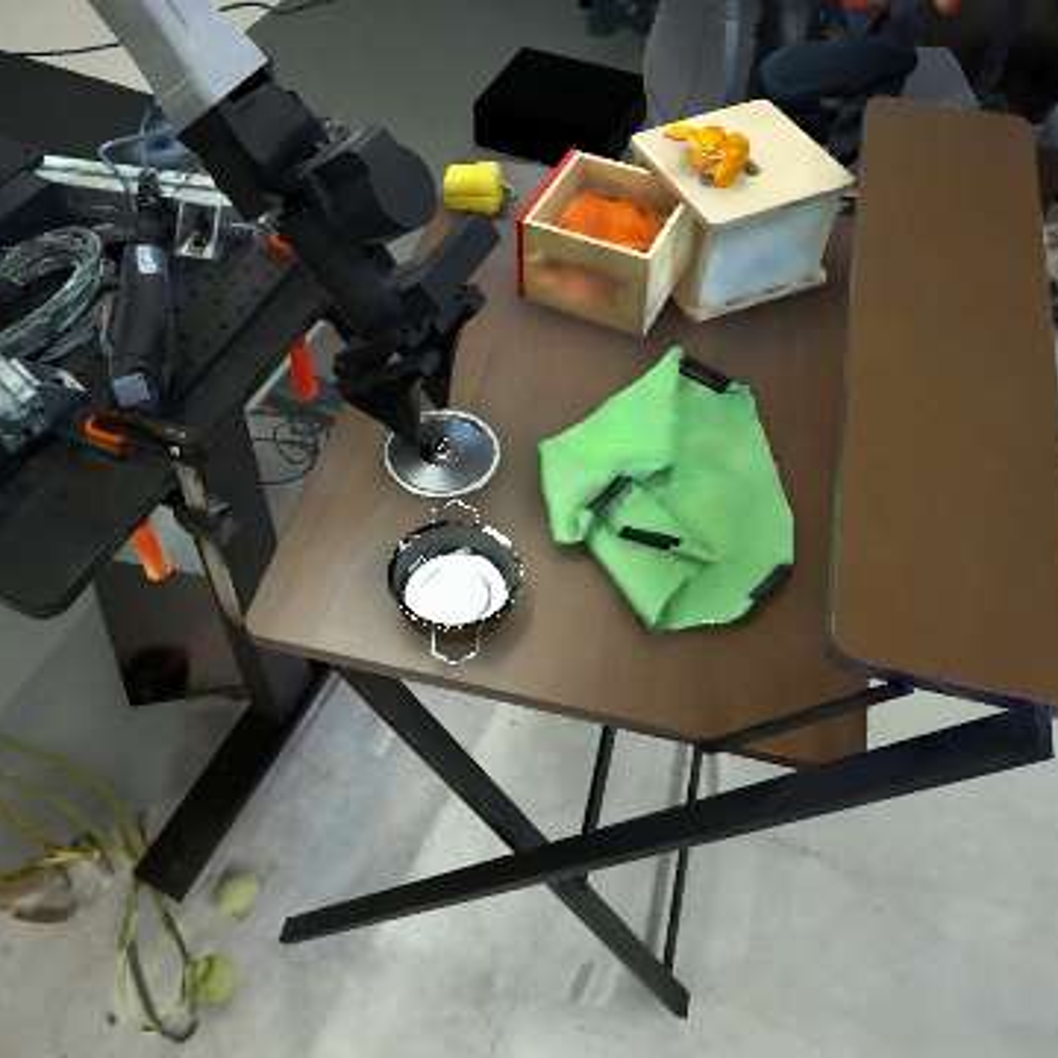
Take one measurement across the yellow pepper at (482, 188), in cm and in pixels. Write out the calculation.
Physical size ≈ 7.4 cm
Edges: (443, 188), (517, 188)
Size in pixels = 517 - 443 = 74 px
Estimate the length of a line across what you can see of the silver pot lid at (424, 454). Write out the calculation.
Physical size ≈ 9.7 cm
Edges: (382, 454), (499, 454)
Size in pixels = 499 - 382 = 117 px
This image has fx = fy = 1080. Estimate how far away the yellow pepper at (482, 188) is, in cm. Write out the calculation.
Depth = focal length * physical size / size in pixels = 1080 * 7.4 / 74 = 108.0 cm
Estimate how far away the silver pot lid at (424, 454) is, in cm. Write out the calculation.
Depth = focal length * physical size / size in pixels = 1080 * 9.7 / 117 = 89.5 cm
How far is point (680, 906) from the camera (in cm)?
132.8
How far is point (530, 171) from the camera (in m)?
1.149
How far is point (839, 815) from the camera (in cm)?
145.5
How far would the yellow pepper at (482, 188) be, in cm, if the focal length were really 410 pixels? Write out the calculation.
Depth = focal length * physical size / size in pixels = 410 * 7.4 / 74 = 41.0 cm
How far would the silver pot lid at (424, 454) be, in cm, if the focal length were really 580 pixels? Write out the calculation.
Depth = focal length * physical size / size in pixels = 580 * 9.7 / 117 = 48.1 cm
